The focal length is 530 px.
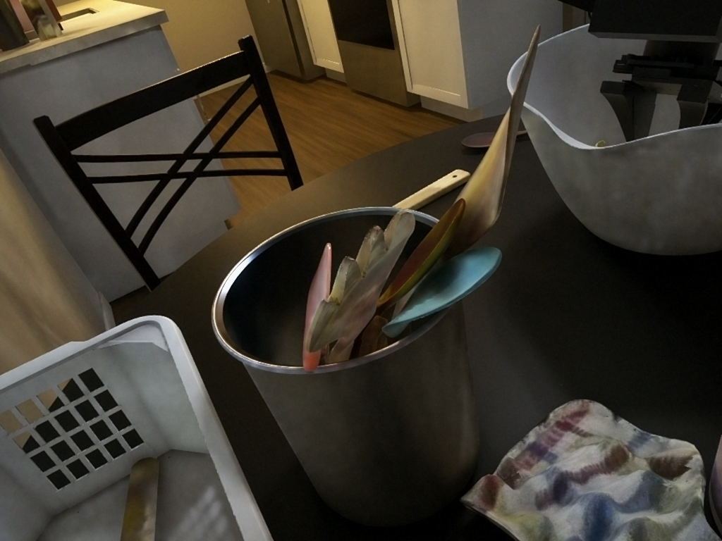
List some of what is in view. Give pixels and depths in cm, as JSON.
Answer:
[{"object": "white plastic basket", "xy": [140, 389], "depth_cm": 39.5}, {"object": "teal utensil", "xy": [431, 289], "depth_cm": 26.6}]

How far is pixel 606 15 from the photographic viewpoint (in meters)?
0.41

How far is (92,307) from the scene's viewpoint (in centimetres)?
184.2

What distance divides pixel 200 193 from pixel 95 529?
1820mm

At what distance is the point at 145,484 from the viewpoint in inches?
15.10

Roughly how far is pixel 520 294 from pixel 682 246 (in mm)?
136

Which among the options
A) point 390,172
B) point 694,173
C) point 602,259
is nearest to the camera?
point 694,173

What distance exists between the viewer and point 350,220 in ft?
1.16

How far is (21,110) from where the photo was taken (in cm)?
168.1

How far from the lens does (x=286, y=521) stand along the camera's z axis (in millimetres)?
358

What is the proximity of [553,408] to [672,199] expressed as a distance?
178 millimetres

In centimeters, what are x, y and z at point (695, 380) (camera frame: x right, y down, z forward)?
(23.4, 7.7, 37.3)

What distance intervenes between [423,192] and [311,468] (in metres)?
0.42

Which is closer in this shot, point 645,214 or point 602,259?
point 645,214

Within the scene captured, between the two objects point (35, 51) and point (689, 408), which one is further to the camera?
point (35, 51)

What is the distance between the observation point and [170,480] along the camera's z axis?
40.4cm

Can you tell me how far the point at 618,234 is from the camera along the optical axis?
46.5cm

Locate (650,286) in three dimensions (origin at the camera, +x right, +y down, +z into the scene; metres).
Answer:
(0.248, 0.014, 0.456)
